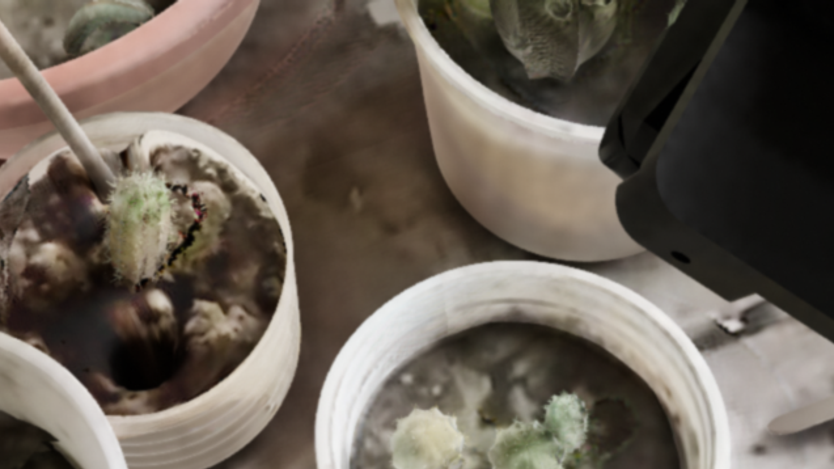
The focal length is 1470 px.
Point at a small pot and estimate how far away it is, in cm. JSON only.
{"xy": [153, 250], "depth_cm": 36.5}
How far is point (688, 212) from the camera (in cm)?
16.0
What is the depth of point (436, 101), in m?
0.388
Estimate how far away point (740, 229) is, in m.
0.161
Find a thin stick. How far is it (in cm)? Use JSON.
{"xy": [90, 161], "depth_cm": 37.3}
